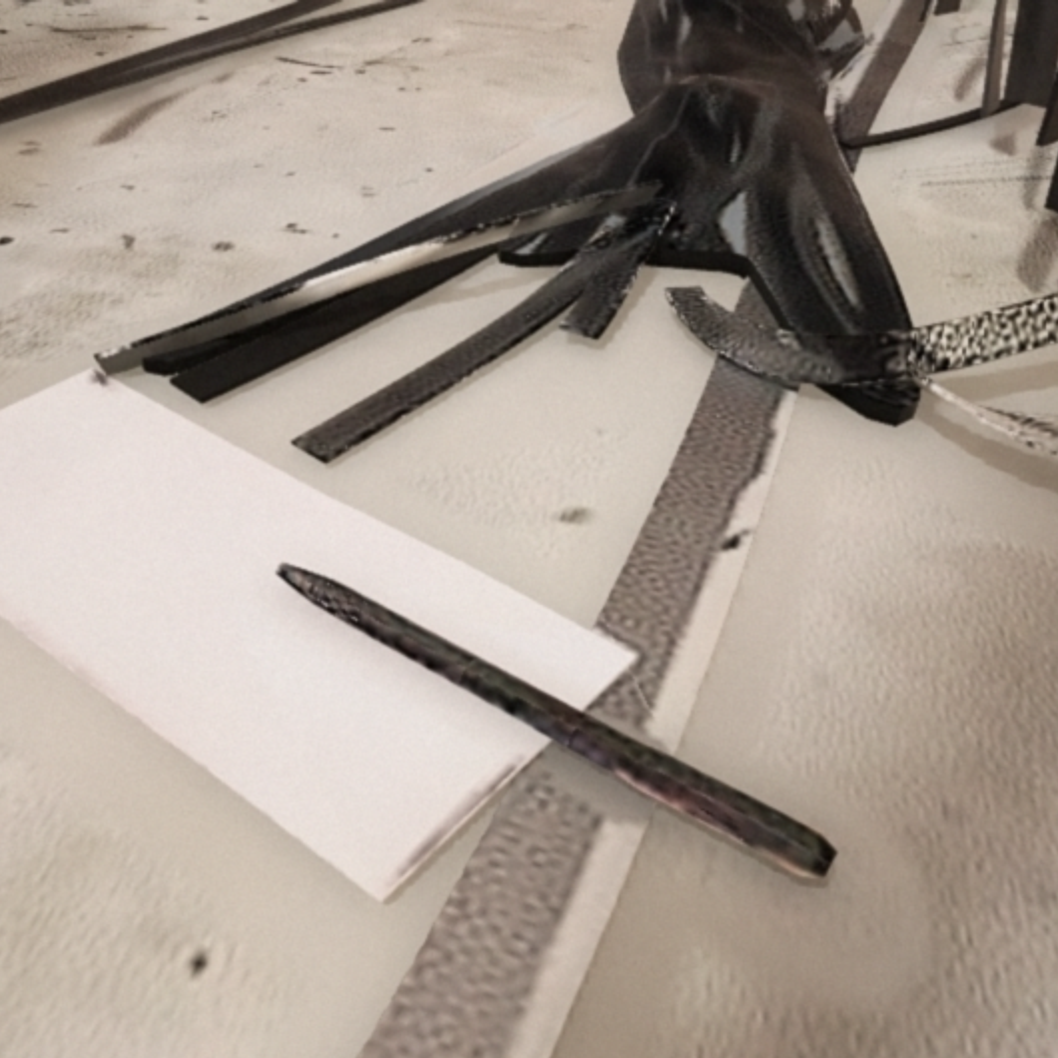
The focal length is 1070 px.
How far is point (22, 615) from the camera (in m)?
0.236
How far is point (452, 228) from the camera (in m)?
0.394
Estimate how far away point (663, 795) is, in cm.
19.9
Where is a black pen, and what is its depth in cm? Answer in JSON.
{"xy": [589, 741], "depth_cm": 20.6}
